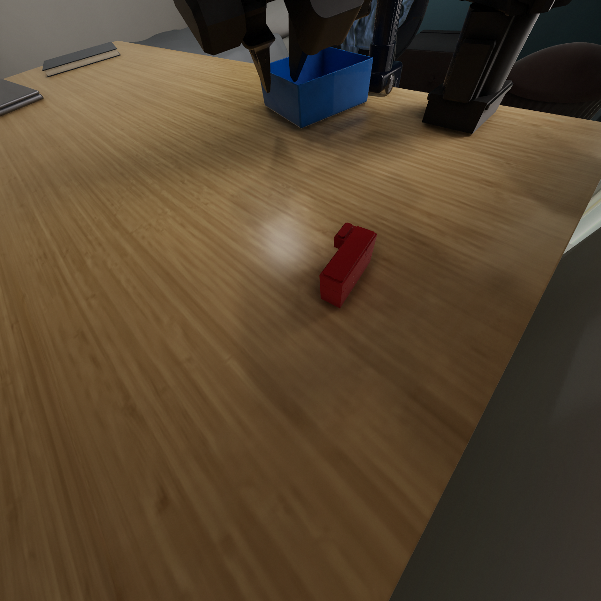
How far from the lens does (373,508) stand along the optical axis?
9.9 cm

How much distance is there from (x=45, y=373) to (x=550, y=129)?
50.8cm

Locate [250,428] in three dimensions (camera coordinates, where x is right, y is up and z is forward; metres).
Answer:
(-0.028, -0.072, 0.121)

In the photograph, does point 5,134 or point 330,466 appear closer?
point 330,466

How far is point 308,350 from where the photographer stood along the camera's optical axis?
0.139 m

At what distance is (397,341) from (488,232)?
123 mm

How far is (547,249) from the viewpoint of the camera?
0.514ft

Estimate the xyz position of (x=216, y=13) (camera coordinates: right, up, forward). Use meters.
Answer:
(-0.065, 0.222, 0.167)

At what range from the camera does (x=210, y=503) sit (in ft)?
0.350

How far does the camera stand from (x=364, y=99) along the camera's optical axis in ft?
0.985

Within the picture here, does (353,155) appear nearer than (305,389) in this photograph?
No

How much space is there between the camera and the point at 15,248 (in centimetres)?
22.9

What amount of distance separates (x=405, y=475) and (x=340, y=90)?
0.393 metres

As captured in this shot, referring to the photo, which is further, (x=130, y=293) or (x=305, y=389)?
(x=130, y=293)

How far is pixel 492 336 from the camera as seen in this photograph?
13.1cm

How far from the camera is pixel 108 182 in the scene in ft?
0.907

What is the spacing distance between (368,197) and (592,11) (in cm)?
199.5
